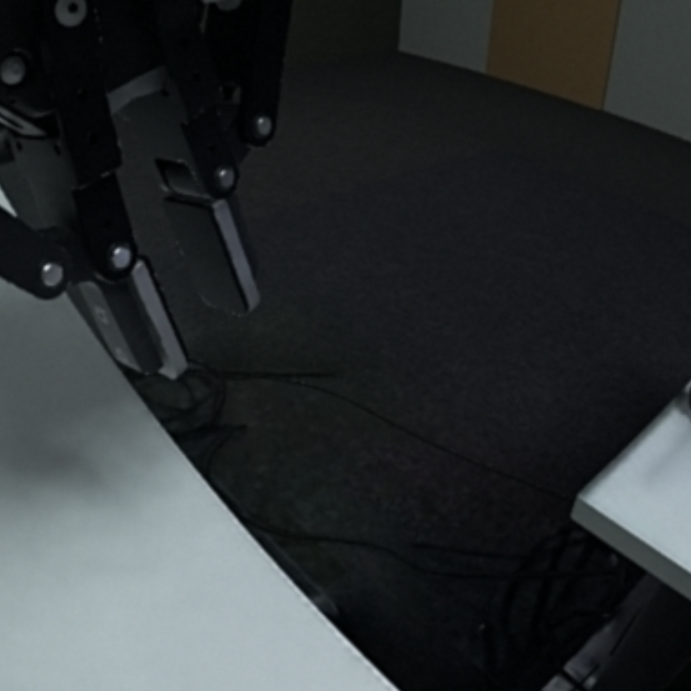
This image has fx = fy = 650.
Input: Please estimate how far the spot at (675, 535) lies from the spot at (317, 613). I need it in millimetres. Digits only.
Output: 152
Input: From where the camera stands, is the spot at (275, 379) or the spot at (135, 617) closer?
Output: spot at (135, 617)
Input: How far away does the spot at (197, 482) sit from the point where this was shot in millimetres? Digits only.
Output: 299
Input: Can you estimate how far the spot at (46, 202) is from the spot at (275, 379) in millimetres? Digits only.
Output: 1366
Input: I need to know: is the spot at (317, 613) over 540 mm from the camera? Return a boolean.
Output: false
Input: Depth-wise, the spot at (46, 202) or the spot at (168, 602): which comes first?
Output: spot at (46, 202)
